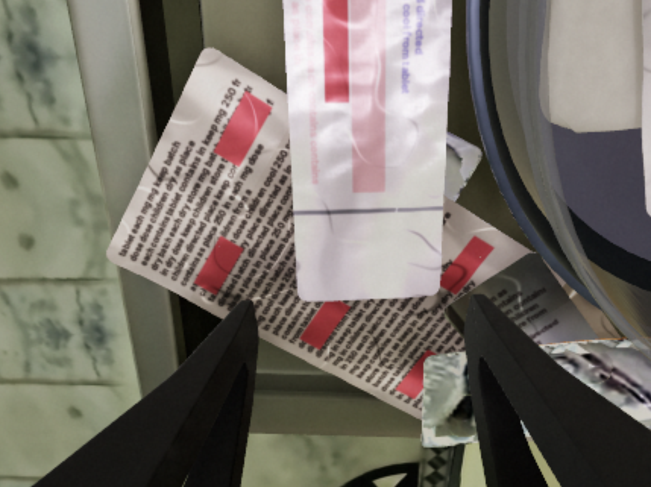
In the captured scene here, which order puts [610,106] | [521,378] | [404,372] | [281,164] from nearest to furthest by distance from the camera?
[521,378]
[610,106]
[281,164]
[404,372]

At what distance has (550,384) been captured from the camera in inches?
3.09

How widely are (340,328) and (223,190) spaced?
58 mm

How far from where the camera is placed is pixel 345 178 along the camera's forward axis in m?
0.133

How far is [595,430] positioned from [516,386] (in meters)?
0.019

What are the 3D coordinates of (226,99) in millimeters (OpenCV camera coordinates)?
(-26, -39, 134)

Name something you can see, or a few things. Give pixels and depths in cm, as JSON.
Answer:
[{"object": "white blister strip", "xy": [360, 210], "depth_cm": 13.6}]

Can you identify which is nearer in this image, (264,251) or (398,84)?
(398,84)

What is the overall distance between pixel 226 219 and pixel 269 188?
0.053 feet

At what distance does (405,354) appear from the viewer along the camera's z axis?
16.3cm

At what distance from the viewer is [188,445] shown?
0.257ft

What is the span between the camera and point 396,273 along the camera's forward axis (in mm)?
142

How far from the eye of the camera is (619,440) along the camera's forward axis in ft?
0.215

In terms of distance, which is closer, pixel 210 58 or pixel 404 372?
pixel 210 58

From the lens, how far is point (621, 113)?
0.117 meters

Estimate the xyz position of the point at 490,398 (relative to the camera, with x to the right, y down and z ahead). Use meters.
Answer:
(0.036, 0.034, 0.106)

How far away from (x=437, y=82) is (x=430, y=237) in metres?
0.042

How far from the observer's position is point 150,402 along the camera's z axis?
81mm
